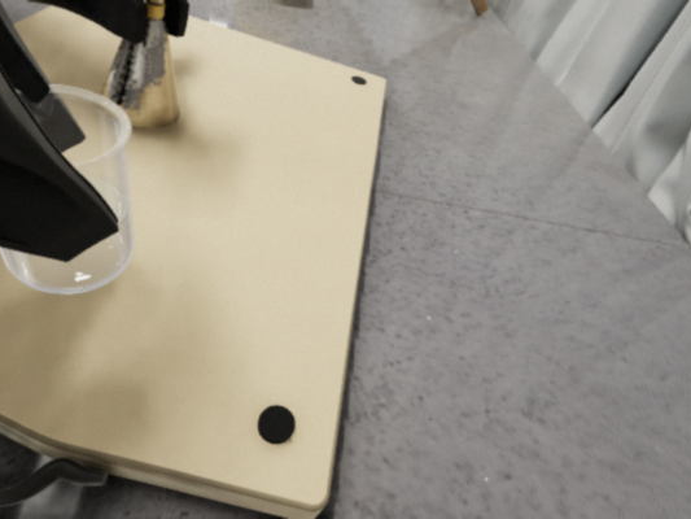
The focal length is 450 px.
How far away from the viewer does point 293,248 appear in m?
0.236

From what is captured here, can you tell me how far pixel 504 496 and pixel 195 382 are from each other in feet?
0.453

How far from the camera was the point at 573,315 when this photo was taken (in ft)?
0.942

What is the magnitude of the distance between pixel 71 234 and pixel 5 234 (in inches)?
0.65

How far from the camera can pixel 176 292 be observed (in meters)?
0.197

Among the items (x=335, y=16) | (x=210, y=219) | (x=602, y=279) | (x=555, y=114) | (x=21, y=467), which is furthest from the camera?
(x=335, y=16)

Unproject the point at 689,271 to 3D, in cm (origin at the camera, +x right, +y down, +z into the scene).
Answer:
(26.9, 1.0, 36.2)

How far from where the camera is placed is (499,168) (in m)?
0.397

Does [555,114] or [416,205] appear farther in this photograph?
[555,114]

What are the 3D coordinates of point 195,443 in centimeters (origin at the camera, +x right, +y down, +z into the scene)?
(-5.3, 6.4, 15.7)

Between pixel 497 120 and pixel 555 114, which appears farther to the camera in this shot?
pixel 555 114

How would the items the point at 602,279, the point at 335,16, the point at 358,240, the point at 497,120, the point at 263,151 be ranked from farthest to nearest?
the point at 335,16, the point at 497,120, the point at 602,279, the point at 263,151, the point at 358,240

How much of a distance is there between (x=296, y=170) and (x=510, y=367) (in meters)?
0.170

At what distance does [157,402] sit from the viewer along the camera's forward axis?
0.162 m

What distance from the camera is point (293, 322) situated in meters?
0.204

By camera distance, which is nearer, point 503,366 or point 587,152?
point 503,366

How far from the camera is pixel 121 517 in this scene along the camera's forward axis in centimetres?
15.0

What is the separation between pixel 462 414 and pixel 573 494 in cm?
5.7

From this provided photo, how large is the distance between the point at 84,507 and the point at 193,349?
0.063 m

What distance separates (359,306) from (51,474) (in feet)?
0.494

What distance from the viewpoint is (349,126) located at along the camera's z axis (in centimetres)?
34.2

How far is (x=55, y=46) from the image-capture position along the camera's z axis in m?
0.308

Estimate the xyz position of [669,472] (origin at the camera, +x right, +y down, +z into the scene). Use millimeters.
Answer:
(158, 104, 225)
